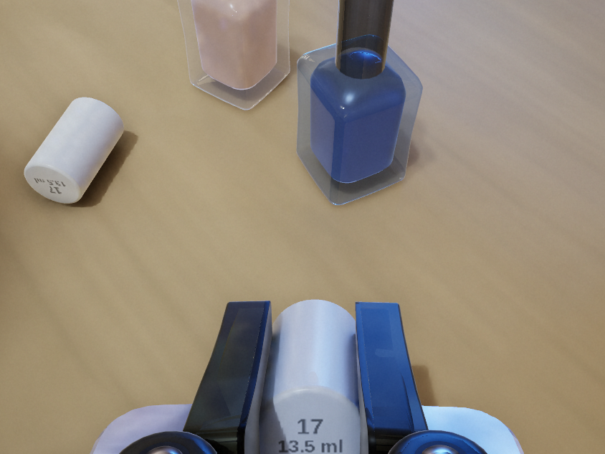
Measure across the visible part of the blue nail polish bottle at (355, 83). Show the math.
Physical size: about 3.4 cm
Opposite edges: (297, 83), (422, 84)
Apparent size = sqrt((422 - 297)^2 + (84 - 83)^2) = 125 px
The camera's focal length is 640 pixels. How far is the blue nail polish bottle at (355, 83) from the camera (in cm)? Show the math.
Depth = focal length * physical size / apparent size = 640 * 3.4 / 125 = 17.4 cm
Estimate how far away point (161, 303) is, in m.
0.164
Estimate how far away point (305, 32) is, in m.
0.242
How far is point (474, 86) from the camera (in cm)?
22.6
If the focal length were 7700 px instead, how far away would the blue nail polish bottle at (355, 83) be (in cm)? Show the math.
Depth = focal length * physical size / apparent size = 7700 * 3.4 / 125 = 209.4 cm
